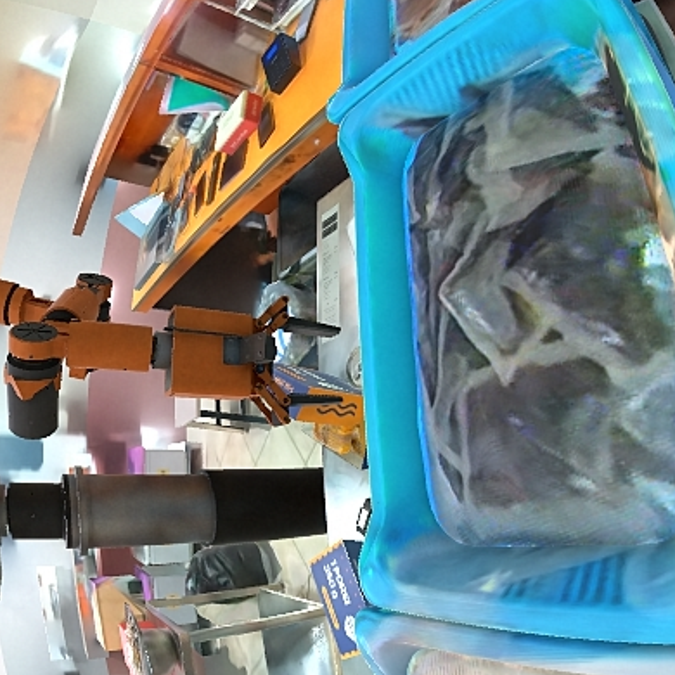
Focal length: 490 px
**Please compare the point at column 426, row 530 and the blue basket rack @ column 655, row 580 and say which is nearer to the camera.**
The blue basket rack @ column 655, row 580.

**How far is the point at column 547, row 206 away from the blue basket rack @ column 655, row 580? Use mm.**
164 millimeters.

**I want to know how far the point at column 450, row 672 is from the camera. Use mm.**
194 millimeters.

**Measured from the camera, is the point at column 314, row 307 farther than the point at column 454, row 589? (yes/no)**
Yes.

